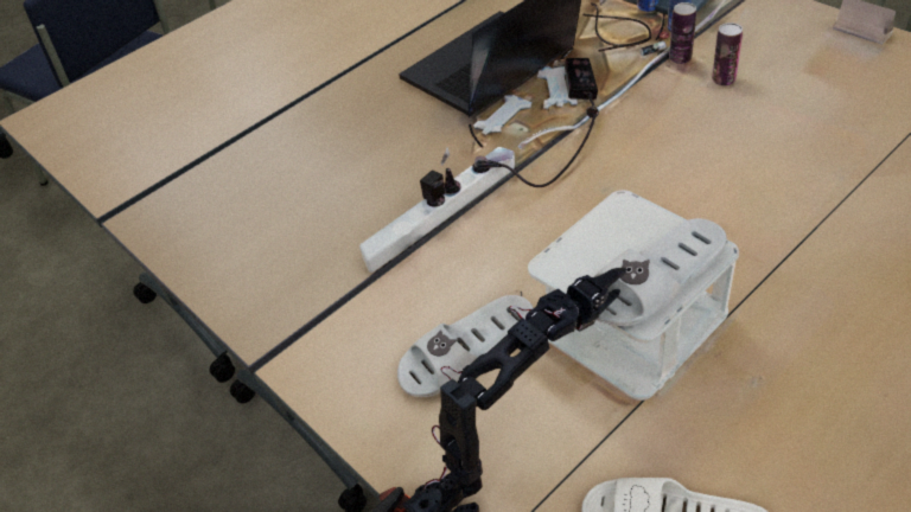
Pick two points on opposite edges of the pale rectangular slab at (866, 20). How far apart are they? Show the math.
Physical span: about 12.4 cm
Opposite edges: (838, 12), (893, 28)
Apparent span = sqrt((893 - 838)^2 + (28 - 12)^2) = 57 px
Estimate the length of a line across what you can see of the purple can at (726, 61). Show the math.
Physical span: about 13.9 cm
Opposite edges: (723, 86), (731, 22)
Apparent span = sqrt((731 - 723)^2 + (86 - 22)^2) = 64 px
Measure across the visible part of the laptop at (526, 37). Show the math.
Physical span: about 40.1 cm
Opposite edges: (433, 96), (581, 3)
Apparent span = sqrt((581 - 433)^2 + (96 - 3)^2) = 175 px
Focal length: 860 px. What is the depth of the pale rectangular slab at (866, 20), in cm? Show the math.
Depth = focal length * physical span / apparent span = 860 * 12.4 / 57 = 187.1 cm
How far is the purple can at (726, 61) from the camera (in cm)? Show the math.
Depth = focal length * physical span / apparent span = 860 * 13.9 / 64 = 186.8 cm
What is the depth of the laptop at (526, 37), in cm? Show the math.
Depth = focal length * physical span / apparent span = 860 * 40.1 / 175 = 197.1 cm
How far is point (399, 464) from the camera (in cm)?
135.3
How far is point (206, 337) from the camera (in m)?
2.38
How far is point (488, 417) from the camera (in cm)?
139.4
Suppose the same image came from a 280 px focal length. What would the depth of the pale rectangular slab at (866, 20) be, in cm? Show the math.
Depth = focal length * physical span / apparent span = 280 * 12.4 / 57 = 60.9 cm
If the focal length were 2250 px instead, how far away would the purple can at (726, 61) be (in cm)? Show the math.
Depth = focal length * physical span / apparent span = 2250 * 13.9 / 64 = 488.7 cm
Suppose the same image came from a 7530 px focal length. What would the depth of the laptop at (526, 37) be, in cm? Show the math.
Depth = focal length * physical span / apparent span = 7530 * 40.1 / 175 = 1725.4 cm
